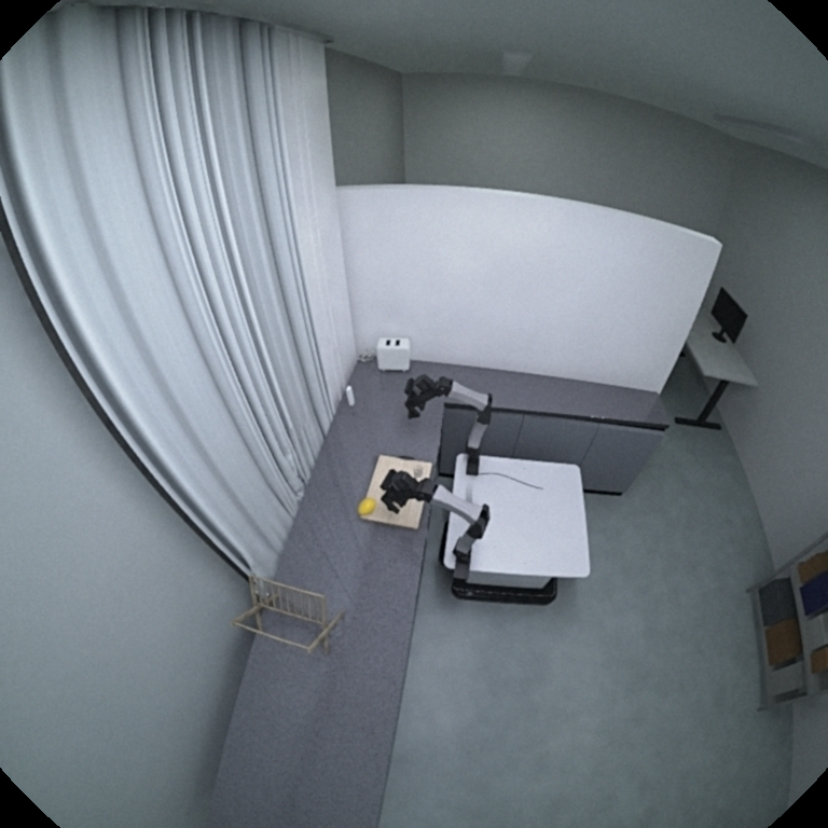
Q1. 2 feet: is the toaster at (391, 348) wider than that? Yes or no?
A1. No

